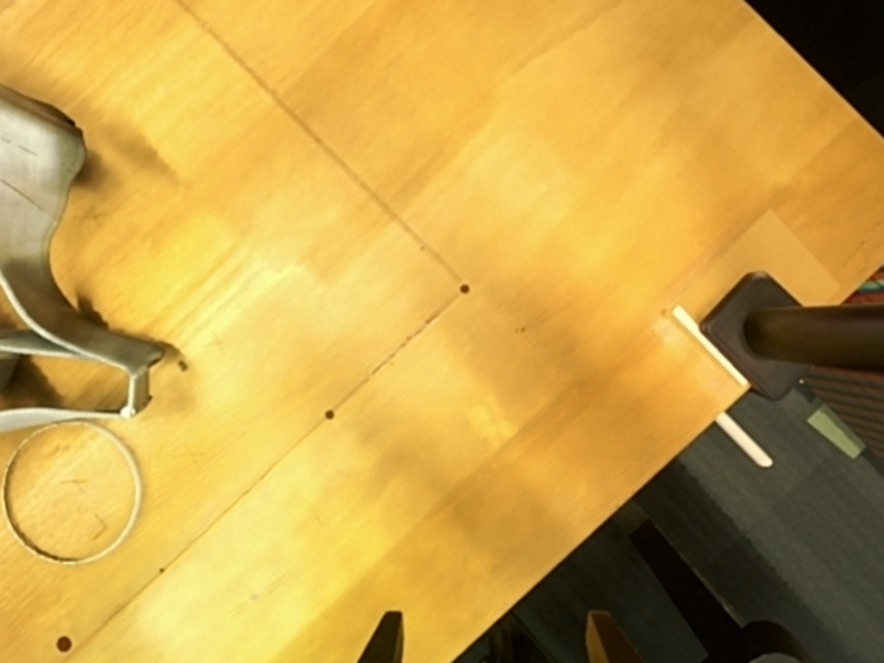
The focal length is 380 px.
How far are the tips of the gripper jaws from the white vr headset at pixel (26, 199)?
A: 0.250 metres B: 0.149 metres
A
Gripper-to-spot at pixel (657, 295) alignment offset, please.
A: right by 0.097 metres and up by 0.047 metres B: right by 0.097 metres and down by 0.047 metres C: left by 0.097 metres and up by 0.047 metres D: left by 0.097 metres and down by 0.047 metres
A
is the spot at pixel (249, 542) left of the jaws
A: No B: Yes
B
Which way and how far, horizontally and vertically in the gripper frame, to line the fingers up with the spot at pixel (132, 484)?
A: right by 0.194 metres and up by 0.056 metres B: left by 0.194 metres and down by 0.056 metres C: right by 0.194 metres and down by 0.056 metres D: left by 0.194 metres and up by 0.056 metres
B
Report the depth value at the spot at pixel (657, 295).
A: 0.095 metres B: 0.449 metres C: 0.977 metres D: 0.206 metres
D
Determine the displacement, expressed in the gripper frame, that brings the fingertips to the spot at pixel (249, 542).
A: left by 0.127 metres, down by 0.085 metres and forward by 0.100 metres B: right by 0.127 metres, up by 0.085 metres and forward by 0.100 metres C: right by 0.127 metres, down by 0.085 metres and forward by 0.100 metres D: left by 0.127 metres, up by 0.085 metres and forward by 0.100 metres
A
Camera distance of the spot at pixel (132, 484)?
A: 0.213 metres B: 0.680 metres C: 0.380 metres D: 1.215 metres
A
